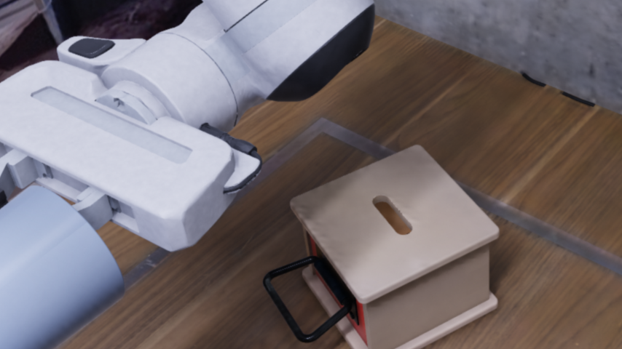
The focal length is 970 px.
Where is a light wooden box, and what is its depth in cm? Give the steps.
Pixel: (418, 265)
Endpoints: (368, 165), (443, 336)
Span in pixels = √((443 - 368)² + (336 - 165)²) = 187 px
Physical span ≈ 18.4 cm
Depth = focal length × physical span / span in pixels = 970 × 18.4 / 187 = 95.4 cm
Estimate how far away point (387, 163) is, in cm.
97.9
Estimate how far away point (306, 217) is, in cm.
92.5
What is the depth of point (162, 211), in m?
0.581
